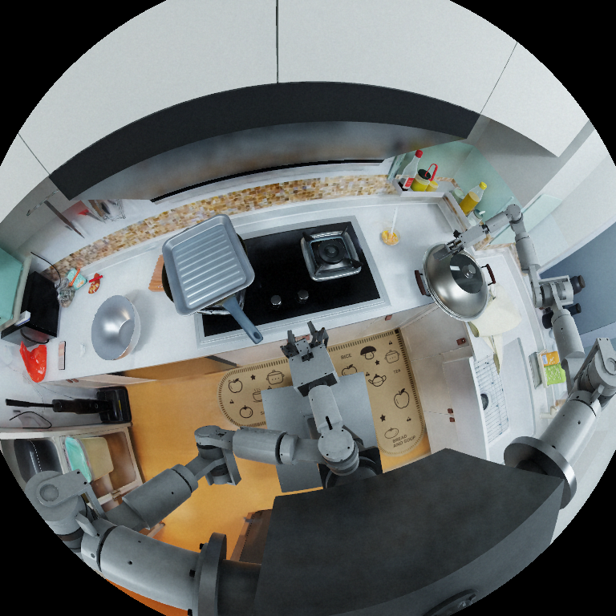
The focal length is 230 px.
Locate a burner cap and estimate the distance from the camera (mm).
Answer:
(335,251), 993 mm

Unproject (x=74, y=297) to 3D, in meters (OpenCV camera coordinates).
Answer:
(-1.361, -0.059, 0.877)

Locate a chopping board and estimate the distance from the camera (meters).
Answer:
[537,213], 0.668 meters

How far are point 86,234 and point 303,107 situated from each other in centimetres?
110.8

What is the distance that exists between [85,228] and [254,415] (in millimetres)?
1527

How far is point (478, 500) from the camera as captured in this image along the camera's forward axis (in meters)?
0.146

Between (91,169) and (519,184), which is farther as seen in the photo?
(519,184)

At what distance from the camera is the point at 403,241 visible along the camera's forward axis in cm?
106.1

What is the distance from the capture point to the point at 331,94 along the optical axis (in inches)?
10.56

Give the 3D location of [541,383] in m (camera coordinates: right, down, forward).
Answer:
(1.397, 0.454, 0.845)

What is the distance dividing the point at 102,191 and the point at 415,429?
6.909 feet

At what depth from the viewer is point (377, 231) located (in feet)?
3.508

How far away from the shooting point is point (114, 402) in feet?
4.352

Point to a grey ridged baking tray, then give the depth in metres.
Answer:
(222, 261), 0.779 metres

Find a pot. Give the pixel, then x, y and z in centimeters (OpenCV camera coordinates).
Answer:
[418,275], at (44.1, -13.0, 85.7)

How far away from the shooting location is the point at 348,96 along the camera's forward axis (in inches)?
10.83

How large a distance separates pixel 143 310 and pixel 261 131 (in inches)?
36.67

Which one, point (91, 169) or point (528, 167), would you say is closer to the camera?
point (91, 169)

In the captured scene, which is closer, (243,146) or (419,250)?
(243,146)

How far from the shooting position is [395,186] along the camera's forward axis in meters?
0.941

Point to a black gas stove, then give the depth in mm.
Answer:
(277, 256), 986 mm

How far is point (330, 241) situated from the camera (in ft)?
3.231
